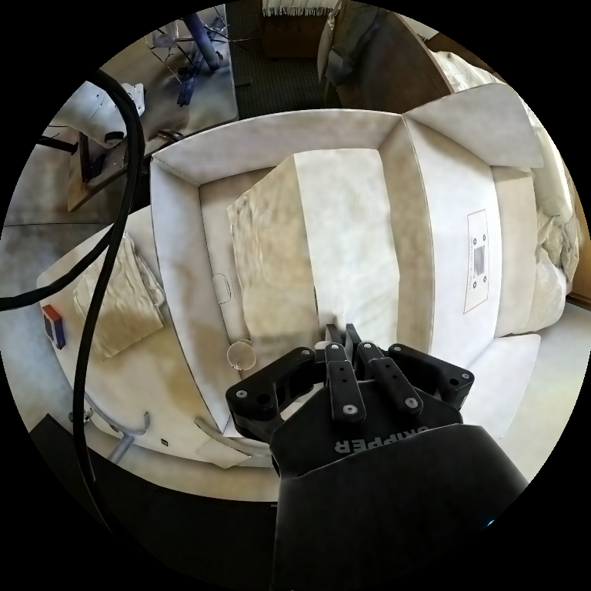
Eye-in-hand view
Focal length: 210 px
Of the point at x=181, y=205 and the point at x=263, y=265, which has the smaller depth?
Looking at the point at x=181, y=205 and the point at x=263, y=265, the camera sits closer to the point at x=263, y=265.
How do the point at x=315, y=403 and the point at x=323, y=324 compare, which is closer to the camera?
From the camera's viewpoint, the closer of the point at x=315, y=403 and the point at x=323, y=324 is the point at x=315, y=403.
please estimate depth for the point at x=91, y=351
In this image, the depth of the point at x=91, y=351 is roughly 39.2cm.
For this image, determine the depth of the point at x=379, y=238.
Measured from the camera, the point at x=379, y=238 is 19.1cm away.
The point at x=427, y=272 is how far from the camera?
The camera sees the point at x=427, y=272 at a depth of 20.3cm.
How far do you reckon the point at x=263, y=265 is from the point at x=427, y=272?
The distance of the point at x=263, y=265 from the point at x=427, y=272 is about 18.2cm.
